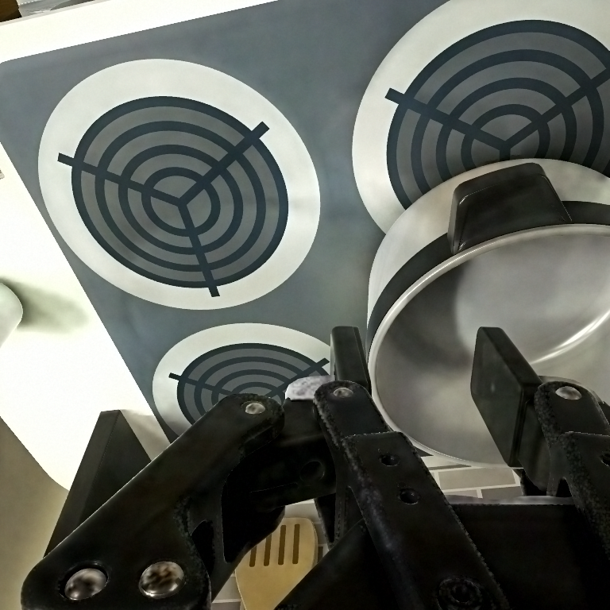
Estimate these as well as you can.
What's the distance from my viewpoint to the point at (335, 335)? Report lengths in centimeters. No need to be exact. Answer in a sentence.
The distance from the camera to the point at (335, 335) is 16 centimeters.
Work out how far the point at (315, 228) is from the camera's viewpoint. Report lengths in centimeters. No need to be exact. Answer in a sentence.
Seen from the camera, the point at (315, 228) lies at a depth of 25 centimeters.
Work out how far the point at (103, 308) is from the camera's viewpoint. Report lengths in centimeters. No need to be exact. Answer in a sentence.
In this image, the depth of the point at (103, 308) is roughly 29 centimeters.
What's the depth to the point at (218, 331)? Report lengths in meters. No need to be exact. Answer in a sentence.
Looking through the camera, the point at (218, 331) is about 0.30 meters away.
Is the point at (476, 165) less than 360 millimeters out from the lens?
yep
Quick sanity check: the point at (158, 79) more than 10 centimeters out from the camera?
yep
